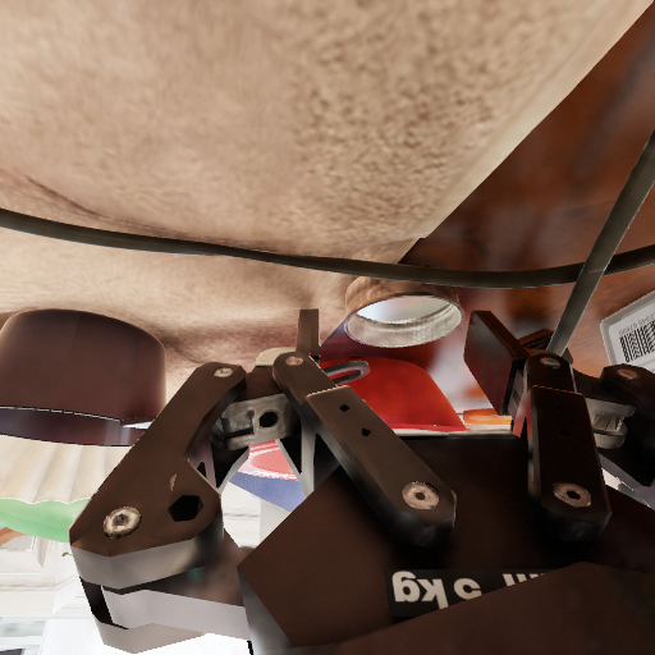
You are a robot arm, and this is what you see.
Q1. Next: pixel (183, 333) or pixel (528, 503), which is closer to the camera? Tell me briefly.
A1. Pixel (183, 333) and pixel (528, 503) differ in depth, and the closer of them is pixel (528, 503).

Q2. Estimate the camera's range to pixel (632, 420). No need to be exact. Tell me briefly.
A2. Looking through the camera, pixel (632, 420) is about 0.12 m away.

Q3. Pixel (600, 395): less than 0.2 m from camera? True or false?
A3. true

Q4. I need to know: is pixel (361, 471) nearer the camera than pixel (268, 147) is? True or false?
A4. true

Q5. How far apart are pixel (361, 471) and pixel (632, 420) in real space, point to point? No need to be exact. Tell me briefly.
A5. distance from pixel (361, 471) to pixel (632, 420) is roughly 0.09 m

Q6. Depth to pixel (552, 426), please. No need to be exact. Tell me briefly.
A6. Pixel (552, 426) is at a depth of 0.09 m.

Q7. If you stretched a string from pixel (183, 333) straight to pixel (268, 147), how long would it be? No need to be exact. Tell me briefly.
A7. As the crow flies, pixel (183, 333) to pixel (268, 147) is 0.12 m.

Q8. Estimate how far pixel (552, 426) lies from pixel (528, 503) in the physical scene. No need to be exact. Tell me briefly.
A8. A straight line from pixel (528, 503) to pixel (552, 426) would be 0.02 m long.

